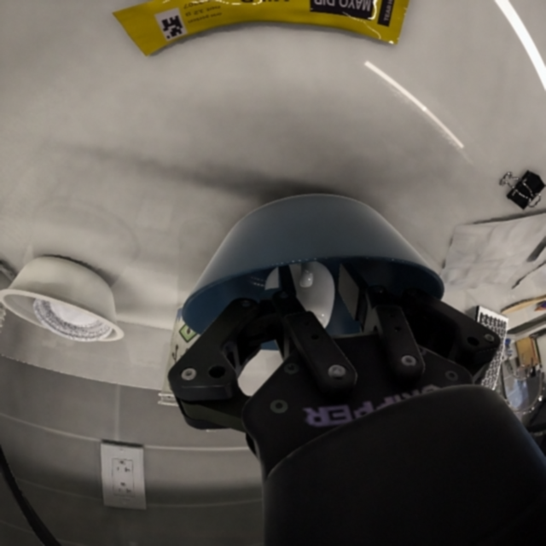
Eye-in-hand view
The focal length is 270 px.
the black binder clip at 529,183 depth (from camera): 0.125 m
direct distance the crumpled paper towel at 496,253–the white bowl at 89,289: 0.417 m
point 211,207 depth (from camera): 0.168 m
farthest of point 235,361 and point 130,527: Point 130,527
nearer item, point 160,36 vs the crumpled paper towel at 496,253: Point 160,36
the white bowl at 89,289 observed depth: 0.209 m
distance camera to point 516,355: 1.181 m
